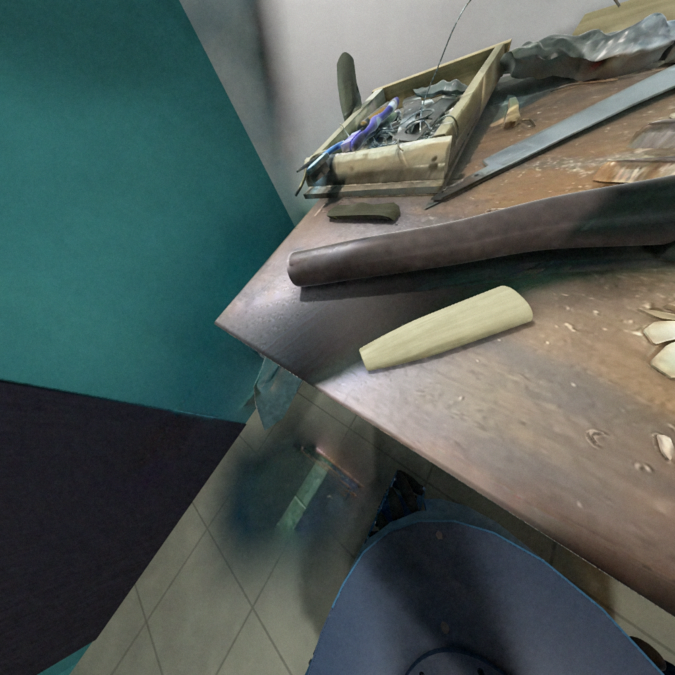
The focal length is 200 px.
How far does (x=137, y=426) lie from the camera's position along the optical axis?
57.6 centimetres

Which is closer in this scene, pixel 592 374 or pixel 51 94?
pixel 592 374

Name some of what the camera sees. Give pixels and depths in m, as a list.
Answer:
- pale wooden stick (486, 313): 0.106 m
- wood chip (660, 331): 0.086 m
- crumpled grey strip (563, 53): 0.190 m
- large grey blade (658, 79): 0.160 m

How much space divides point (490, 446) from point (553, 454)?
2.1 centimetres

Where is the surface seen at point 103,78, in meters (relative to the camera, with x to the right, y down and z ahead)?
(-0.419, -0.463, 0.354)

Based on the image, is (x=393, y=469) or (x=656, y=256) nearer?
(x=656, y=256)

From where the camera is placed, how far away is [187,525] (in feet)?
2.61

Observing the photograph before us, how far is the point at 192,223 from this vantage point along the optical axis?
0.52m

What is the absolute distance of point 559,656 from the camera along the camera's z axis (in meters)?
0.29

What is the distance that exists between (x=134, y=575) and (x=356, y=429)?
3.223ft

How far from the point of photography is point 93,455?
1.706ft

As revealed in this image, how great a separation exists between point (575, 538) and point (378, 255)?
0.15m

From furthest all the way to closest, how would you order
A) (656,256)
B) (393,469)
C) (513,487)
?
(393,469)
(656,256)
(513,487)

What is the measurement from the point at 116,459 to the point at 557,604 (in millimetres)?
1005

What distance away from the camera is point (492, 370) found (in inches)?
3.96

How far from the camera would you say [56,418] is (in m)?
0.44

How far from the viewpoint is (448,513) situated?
16.77 inches

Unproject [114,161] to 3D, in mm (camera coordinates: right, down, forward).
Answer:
(-443, -350, 393)
